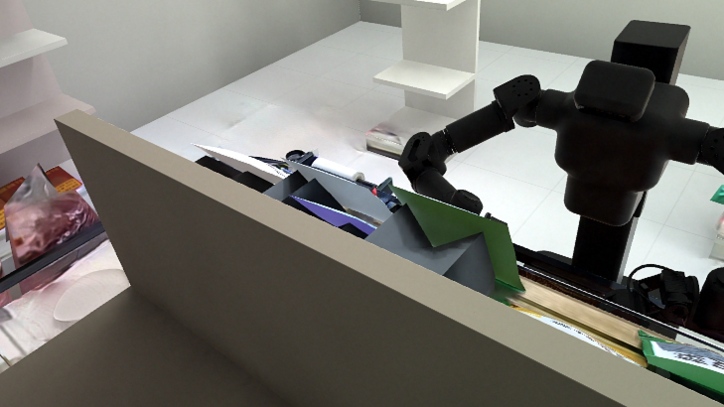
**is the point at 586,176 more distant from the lens than the point at 203,299**
yes

**Straight-line distance, the purple bag at 336,214 to the point at 586,176?**
796 millimetres

**Would the point at 277,186 be more than 500 millimetres from the camera in this shot?**
yes

**What's the distance to the point at 523,110 from the camera position?**
I'd estimate 1416 millimetres.

**Measure the point at 523,110 to the point at 438,153, straight line.**
The distance is about 245 millimetres.

**quick check: the purple bag at 336,214 or the point at 438,153 closer to cam?**
The purple bag at 336,214 is closer to the camera.

**Checking: how far is the point at 250,199 from my camera right now?**
I'd estimate 613 millimetres.

**how far away is the point at 156,152 from the camera in this shot**
The camera is 719 millimetres from the point at 156,152.

